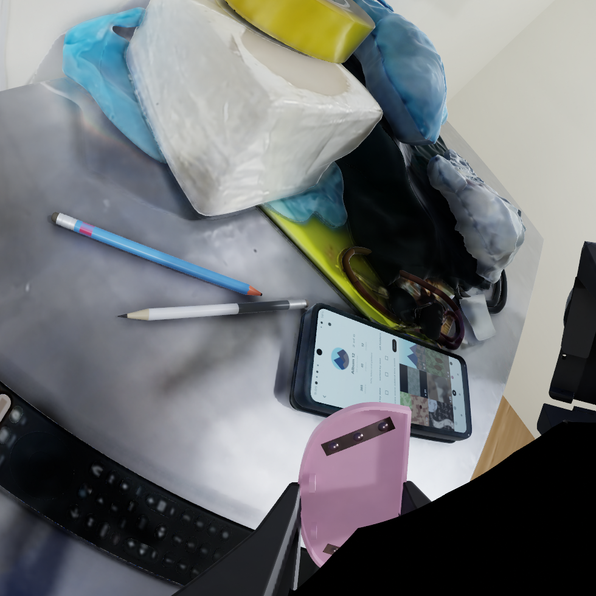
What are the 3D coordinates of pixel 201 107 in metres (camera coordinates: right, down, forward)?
(-0.066, -0.125, 0.235)

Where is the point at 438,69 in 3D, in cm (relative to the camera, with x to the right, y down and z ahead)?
(11.5, -19.2, 27.7)

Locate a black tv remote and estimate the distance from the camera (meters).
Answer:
[131,519], 0.160 meters

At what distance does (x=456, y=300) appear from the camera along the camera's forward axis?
1.378 feet

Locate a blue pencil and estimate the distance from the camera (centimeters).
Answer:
[88,231], 22.9 centimeters

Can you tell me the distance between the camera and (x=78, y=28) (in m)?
0.243

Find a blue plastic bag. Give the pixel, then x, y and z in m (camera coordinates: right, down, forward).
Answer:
[84,64], at (-0.178, -0.185, 0.249)

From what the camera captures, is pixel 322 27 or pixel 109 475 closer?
pixel 109 475

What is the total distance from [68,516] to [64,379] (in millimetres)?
75

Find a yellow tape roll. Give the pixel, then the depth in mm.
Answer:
(306,10), 223 mm

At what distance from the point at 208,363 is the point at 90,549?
133 mm

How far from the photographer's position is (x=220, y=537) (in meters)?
0.176

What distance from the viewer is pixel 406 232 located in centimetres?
36.3

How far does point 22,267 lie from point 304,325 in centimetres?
19.4

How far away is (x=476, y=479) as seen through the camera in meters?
0.014

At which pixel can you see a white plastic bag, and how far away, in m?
[496, 227], 0.310 m

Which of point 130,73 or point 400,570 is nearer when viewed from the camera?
point 400,570

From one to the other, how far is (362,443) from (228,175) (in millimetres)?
182

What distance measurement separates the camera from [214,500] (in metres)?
0.201

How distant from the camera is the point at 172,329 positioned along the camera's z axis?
0.239 meters

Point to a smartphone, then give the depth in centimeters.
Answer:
(345, 361), 27.4 centimeters

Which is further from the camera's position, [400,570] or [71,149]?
[71,149]

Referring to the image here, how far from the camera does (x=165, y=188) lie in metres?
0.286
